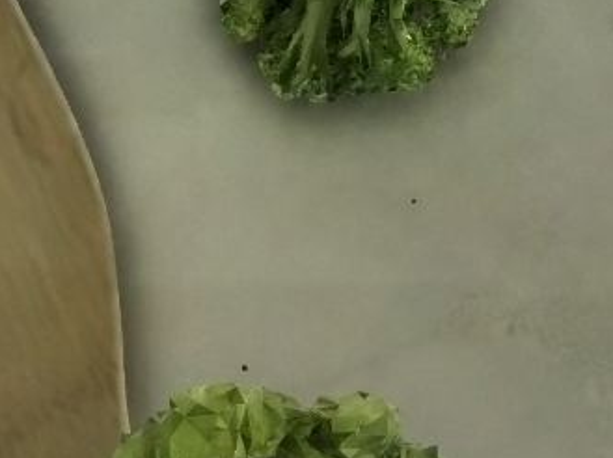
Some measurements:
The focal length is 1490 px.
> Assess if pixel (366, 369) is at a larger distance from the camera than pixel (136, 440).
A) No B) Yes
B
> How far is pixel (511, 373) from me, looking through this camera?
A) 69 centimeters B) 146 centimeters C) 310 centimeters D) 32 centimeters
D
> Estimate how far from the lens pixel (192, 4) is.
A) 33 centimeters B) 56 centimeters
A
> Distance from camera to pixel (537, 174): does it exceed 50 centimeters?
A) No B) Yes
A
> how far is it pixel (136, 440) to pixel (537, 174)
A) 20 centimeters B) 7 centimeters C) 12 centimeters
A
